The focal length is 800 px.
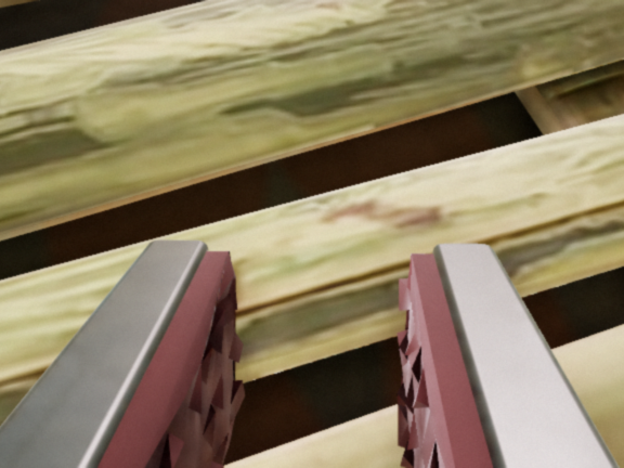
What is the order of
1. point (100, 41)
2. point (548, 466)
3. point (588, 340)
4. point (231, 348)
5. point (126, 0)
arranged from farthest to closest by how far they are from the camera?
1. point (126, 0)
2. point (100, 41)
3. point (588, 340)
4. point (231, 348)
5. point (548, 466)

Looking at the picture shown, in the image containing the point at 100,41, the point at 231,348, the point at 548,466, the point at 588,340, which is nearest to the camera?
the point at 548,466

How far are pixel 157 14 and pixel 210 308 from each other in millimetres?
78

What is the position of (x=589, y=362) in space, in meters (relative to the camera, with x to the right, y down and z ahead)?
(0.032, 0.015, 0.091)

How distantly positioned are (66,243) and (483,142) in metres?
0.075

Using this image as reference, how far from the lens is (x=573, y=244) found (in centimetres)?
10.0

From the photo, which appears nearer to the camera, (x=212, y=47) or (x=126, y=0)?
(x=212, y=47)

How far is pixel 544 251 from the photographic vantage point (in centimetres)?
10.0

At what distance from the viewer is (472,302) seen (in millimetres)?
59

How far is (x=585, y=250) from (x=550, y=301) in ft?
0.087

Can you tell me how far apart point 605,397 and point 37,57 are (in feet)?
0.289

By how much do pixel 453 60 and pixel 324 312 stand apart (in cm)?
4.6

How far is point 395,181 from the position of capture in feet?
0.353

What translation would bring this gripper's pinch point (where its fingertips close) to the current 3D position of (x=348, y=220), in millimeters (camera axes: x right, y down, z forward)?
(4, -11, 28)

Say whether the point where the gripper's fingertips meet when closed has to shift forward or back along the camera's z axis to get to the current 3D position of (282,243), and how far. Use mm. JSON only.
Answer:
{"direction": "forward", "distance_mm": 26}

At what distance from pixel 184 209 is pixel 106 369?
0.089 metres

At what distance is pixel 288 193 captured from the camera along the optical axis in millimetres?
139

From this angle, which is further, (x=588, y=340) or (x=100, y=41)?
(x=100, y=41)

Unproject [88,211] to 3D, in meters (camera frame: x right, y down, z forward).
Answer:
(-0.030, -0.003, 0.108)

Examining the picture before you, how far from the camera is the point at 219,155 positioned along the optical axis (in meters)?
0.109

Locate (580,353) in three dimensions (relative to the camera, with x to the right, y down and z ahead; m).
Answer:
(0.031, 0.014, 0.092)

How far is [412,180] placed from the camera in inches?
4.22

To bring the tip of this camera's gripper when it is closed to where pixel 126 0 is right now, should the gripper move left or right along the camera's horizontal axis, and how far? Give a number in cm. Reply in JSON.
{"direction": "left", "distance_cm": 4.0}

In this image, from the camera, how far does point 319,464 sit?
0.084m

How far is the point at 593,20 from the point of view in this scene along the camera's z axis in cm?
12.3

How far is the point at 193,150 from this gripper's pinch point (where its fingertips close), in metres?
0.043
